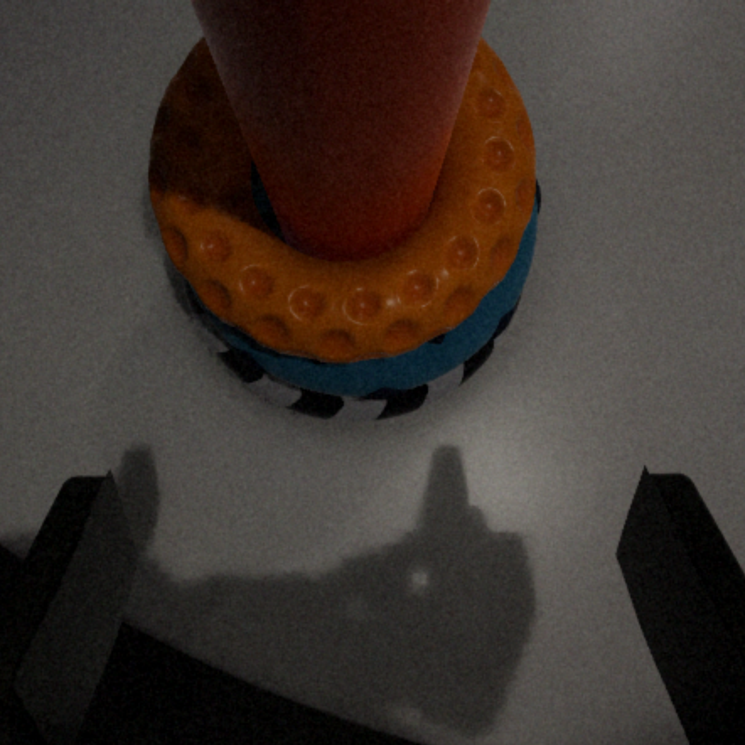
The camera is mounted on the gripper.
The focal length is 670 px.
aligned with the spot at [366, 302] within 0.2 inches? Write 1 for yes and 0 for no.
0
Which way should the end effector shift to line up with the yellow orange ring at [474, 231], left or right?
right
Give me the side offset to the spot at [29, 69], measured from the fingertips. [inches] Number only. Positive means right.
-4.5
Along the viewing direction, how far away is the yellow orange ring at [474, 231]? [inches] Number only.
5.7
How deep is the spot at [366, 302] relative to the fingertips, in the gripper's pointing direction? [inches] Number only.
1.4
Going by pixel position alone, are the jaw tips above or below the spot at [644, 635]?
above
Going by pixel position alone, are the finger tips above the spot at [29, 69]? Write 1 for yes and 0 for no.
0
